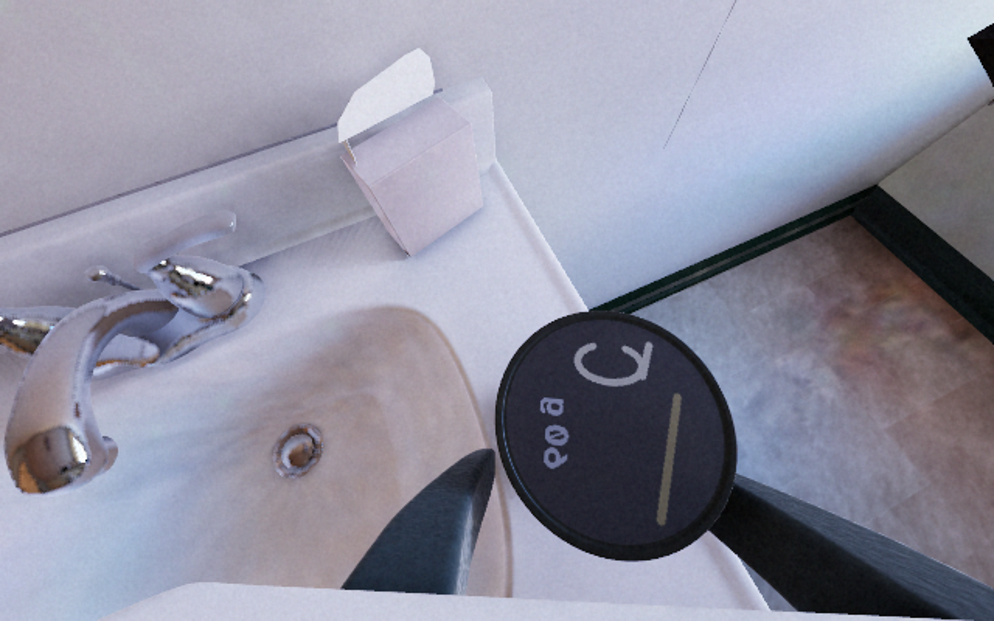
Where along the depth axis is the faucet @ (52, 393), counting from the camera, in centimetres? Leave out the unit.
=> 16.5
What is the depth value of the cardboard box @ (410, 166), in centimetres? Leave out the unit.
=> 20.3
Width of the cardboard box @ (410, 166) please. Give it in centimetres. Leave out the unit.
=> 8.5
